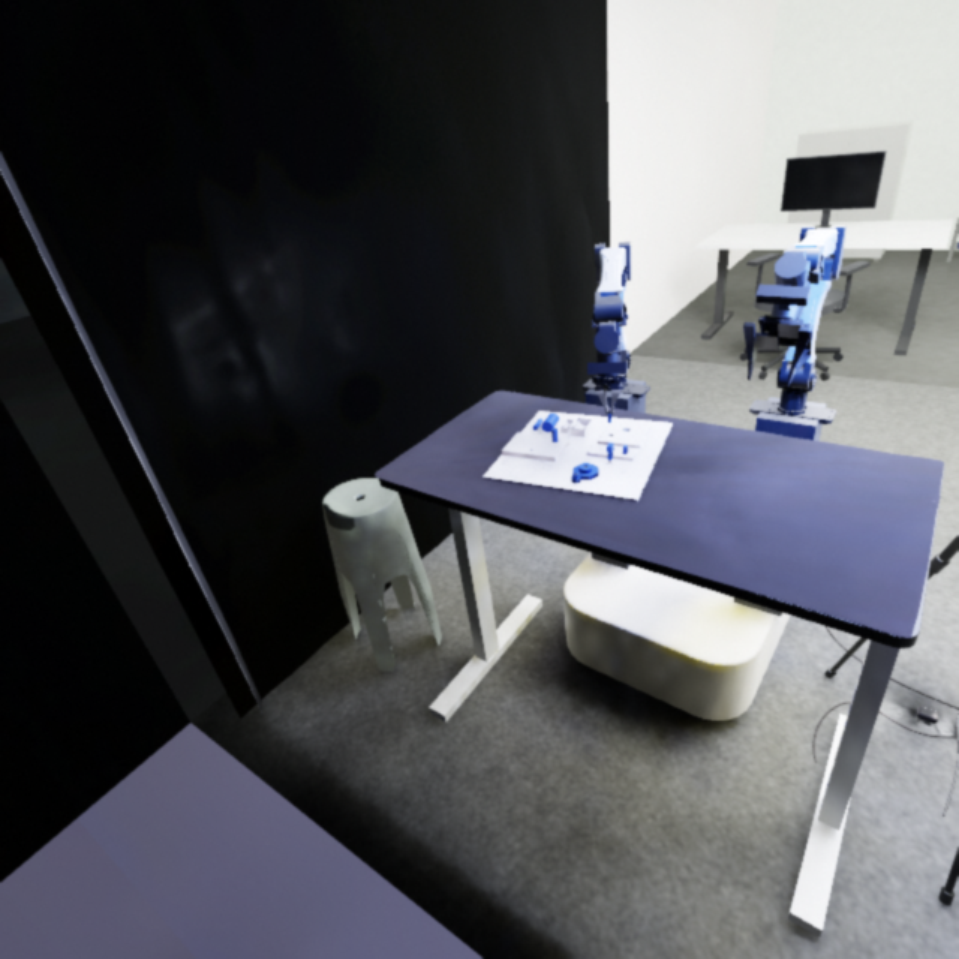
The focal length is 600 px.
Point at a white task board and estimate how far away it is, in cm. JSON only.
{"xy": [529, 448], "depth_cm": 154.0}
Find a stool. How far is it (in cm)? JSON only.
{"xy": [363, 516], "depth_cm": 192.9}
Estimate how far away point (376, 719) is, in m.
2.061
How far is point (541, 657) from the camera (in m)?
2.206
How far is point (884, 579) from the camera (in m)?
1.024
